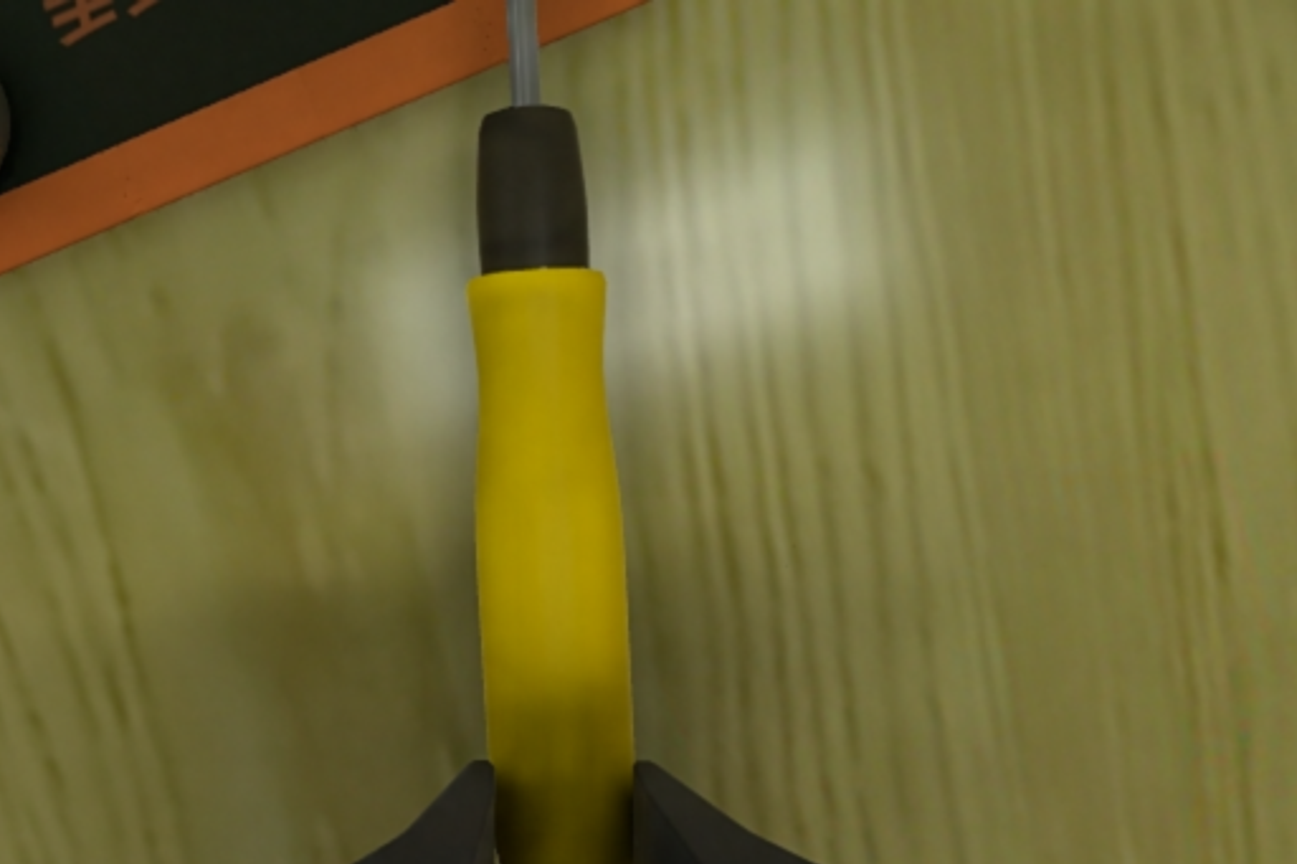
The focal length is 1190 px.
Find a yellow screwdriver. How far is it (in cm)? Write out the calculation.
Location: (558, 591)
Endpoints: (476, 457), (612, 449)
Apparent size = √((612 − 476)² + (457 − 449)²) = 136 px
Physical size ≈ 1.6 cm
Distance = focal length × physical size / apparent size = 1190 × 1.6 / 136 = 14.0 cm
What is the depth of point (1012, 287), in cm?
17.7
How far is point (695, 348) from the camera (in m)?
0.179
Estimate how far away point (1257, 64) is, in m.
0.171
